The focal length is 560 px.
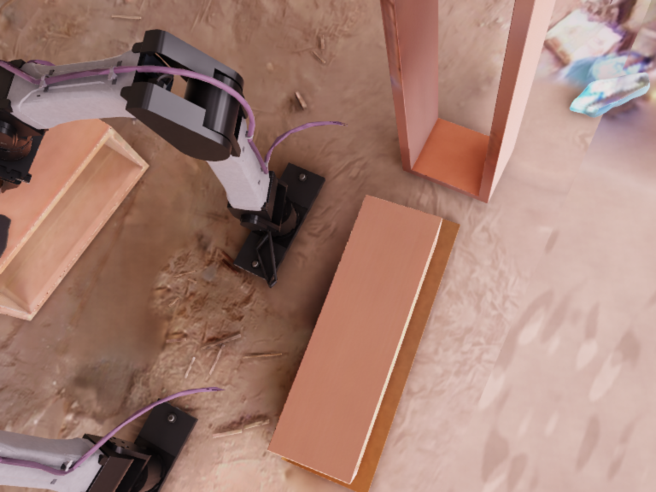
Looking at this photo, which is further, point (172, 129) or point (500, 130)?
point (500, 130)

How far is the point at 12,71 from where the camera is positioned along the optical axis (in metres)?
0.637

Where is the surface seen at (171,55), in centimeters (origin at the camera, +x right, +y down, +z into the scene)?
(-16.0, -19.4, 57.5)

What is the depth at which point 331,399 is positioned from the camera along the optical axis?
0.752 metres

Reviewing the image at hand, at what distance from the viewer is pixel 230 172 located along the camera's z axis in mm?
731

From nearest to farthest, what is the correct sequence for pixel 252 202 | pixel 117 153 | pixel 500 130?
pixel 500 130 < pixel 252 202 < pixel 117 153

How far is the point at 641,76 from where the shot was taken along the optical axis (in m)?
0.958

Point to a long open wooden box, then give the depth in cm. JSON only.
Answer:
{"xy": [448, 144], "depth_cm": 96.7}

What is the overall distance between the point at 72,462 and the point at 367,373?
1.293 feet

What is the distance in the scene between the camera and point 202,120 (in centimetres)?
59.1

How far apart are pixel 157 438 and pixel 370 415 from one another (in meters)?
0.373

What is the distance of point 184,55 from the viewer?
23.06 inches

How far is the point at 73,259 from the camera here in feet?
3.327

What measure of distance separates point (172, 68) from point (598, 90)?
2.415 ft

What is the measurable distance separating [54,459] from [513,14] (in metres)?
0.715

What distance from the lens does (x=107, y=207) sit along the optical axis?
103.6 centimetres

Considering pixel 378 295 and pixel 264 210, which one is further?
pixel 264 210

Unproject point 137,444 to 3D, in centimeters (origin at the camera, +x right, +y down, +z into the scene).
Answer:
(-30.4, 31.7, 90.0)
